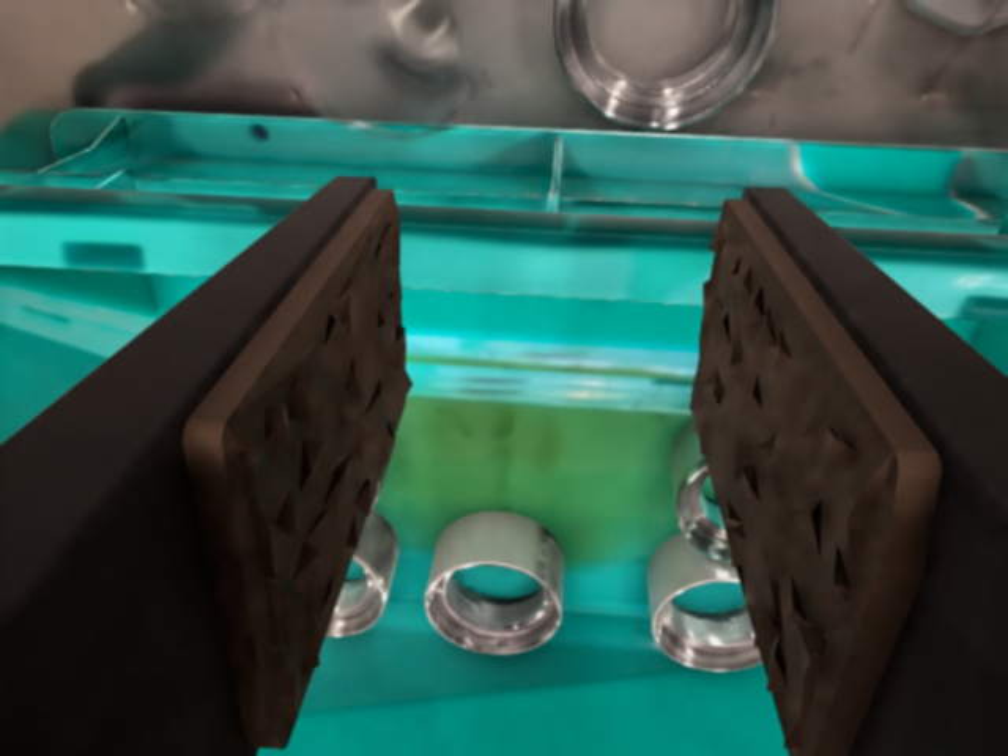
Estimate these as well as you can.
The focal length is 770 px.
(1) Work out how far the silver metal ring at (481, 621) is from the camera's viewpoint. I need it in inches. Roughly is fine.
Solution: Approx. 17 inches
(2) How wide is the silver metal ring at (481, 621), for grasping purposes in inches? Roughly is fine.
Solution: Approx. 3 inches
